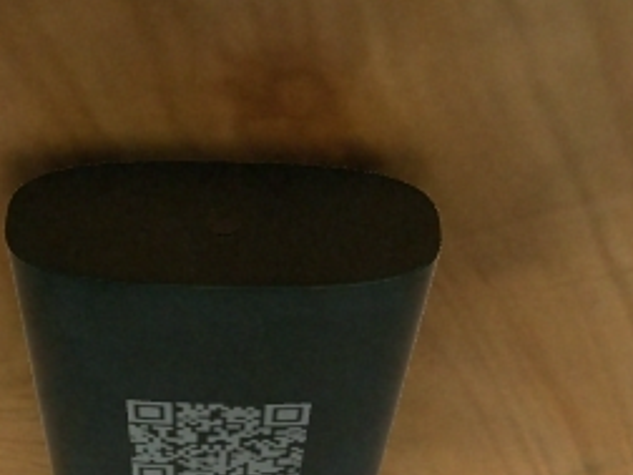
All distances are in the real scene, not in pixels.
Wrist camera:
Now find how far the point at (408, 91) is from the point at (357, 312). 2.1 centimeters
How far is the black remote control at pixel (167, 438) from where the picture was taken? 13.8 centimeters
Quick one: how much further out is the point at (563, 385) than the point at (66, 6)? 5.7 centimeters
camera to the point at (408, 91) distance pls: 11.9 centimeters
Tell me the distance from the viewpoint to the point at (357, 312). 12.1 centimeters
